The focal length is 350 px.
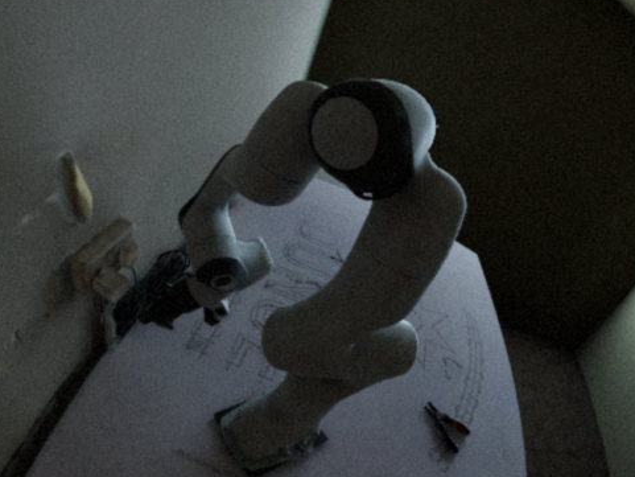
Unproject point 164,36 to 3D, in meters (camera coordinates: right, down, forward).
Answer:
(-0.268, -0.365, 0.502)

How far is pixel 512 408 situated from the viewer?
0.992 meters

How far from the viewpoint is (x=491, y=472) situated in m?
0.761

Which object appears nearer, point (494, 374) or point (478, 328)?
point (494, 374)

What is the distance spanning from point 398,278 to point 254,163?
224mm

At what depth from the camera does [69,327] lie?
54.3 cm

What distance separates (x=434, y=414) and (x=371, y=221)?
72.5 centimetres

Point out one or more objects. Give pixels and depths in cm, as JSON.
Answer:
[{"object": "red black pliers", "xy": [446, 441], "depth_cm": 77.0}]

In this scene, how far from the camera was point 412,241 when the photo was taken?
1.157 feet

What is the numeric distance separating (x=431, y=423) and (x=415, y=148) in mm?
814

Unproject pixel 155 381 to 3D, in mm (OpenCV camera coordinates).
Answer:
(-364, 327, 677)

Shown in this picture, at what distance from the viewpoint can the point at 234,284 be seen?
2.050 ft

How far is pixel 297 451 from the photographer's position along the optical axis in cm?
65.1

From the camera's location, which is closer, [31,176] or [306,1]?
[31,176]

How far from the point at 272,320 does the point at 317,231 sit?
2.956ft

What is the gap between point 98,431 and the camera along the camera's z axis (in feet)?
1.741

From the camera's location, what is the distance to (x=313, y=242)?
129.9cm

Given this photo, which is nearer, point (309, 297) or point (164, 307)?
point (309, 297)
